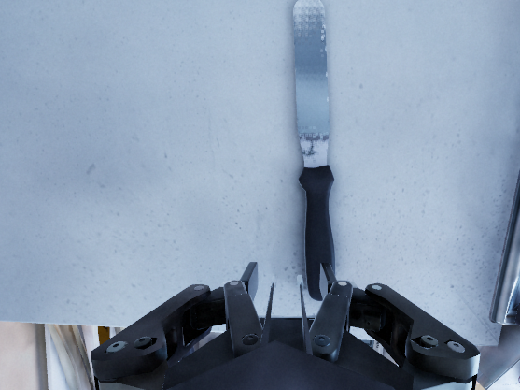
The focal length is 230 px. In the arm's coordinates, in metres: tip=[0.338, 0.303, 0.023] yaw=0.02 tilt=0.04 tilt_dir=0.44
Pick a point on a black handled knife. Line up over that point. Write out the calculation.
Black handled knife: pixel (318, 121)
Where the gripper would land: (288, 253)
Error right in the image ≈ 0.029 m
Error up in the image ≈ 0.129 m
Image right, in the arm's axes = (cos(yaw), sin(yaw)) = (cos(0.02), sin(0.02)) = (1.000, 0.020)
Image up, in the arm's axes = (-sin(yaw), cos(yaw)) = (-0.020, 1.000)
Move = error right · image right + error up · image up = 0.029 · (1.000, 0.020) + 0.129 · (-0.020, 1.000) = (0.026, 0.130) m
New position = tip + move = (0.338, 0.303) + (0.026, 0.130) = (0.364, 0.433) m
Length of the move = √(0.026² + 0.130²) = 0.133 m
Already lined up (within 0.02 m)? 0.133 ≥ 0.02, so no
